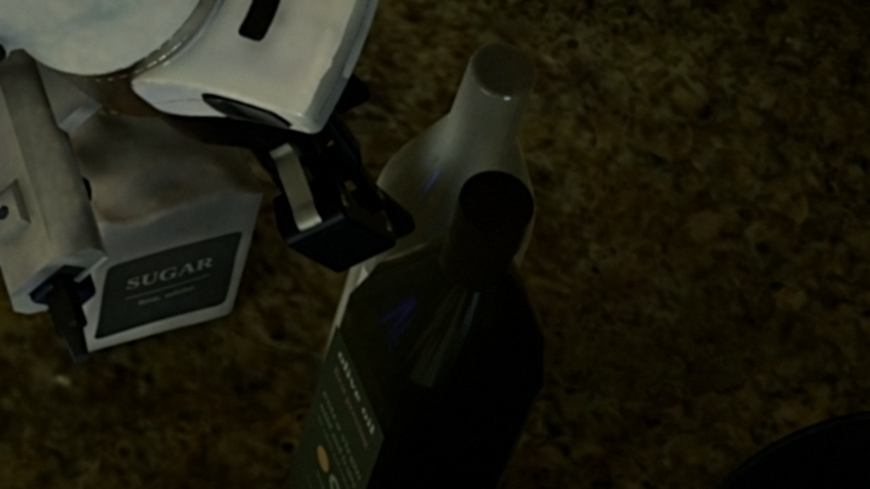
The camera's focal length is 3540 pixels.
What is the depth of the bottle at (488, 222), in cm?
147.5
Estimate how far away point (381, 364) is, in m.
1.546
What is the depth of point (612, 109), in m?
1.888
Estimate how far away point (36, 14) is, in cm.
119.3
